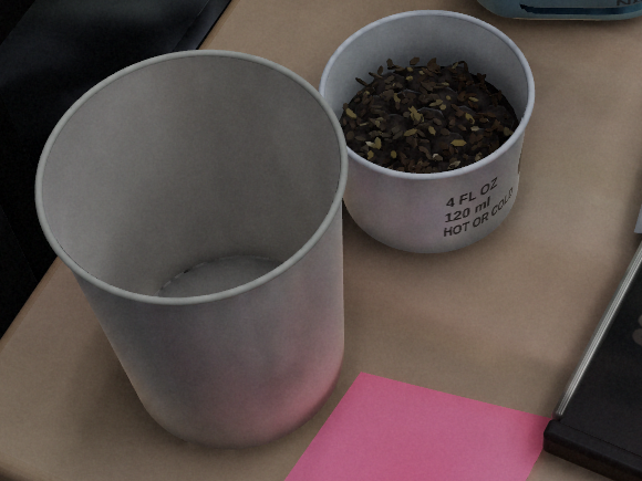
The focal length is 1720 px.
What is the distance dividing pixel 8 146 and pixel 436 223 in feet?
1.913

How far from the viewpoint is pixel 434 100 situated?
0.657m

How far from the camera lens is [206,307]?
0.530 metres

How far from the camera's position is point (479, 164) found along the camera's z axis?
0.617 metres

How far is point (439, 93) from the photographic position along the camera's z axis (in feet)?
2.169

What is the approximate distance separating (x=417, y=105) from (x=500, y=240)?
62 millimetres

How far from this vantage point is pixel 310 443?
2.040 ft

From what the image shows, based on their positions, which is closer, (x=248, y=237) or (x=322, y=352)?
(x=322, y=352)

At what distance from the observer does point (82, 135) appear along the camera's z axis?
578 millimetres

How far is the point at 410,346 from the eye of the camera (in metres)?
0.643

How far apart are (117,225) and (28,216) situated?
2.034ft

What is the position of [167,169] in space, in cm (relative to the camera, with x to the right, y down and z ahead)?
(-5.5, -2.5, 61.8)

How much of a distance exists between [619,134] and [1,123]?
1.868 feet

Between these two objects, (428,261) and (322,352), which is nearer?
(322,352)

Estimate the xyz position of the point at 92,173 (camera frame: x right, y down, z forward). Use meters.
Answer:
(-0.079, -0.023, 0.591)

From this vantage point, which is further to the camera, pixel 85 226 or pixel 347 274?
pixel 347 274

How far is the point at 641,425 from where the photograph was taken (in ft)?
1.969
